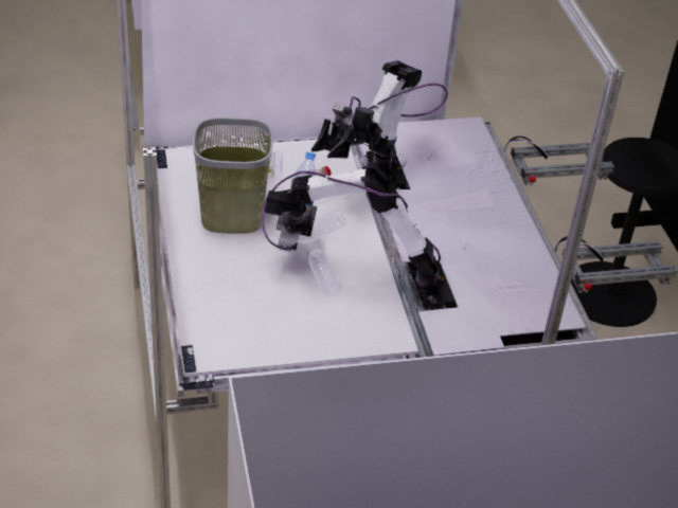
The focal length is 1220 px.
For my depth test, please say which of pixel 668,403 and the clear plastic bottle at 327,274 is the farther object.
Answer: clear plastic bottle at 327,274
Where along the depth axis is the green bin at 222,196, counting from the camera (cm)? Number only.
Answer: 390
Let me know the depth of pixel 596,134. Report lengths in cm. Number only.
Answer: 316
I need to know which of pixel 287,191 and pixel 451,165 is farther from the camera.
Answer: pixel 451,165
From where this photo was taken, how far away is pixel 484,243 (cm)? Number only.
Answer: 405
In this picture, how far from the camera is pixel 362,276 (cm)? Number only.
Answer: 390
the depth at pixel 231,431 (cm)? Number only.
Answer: 227
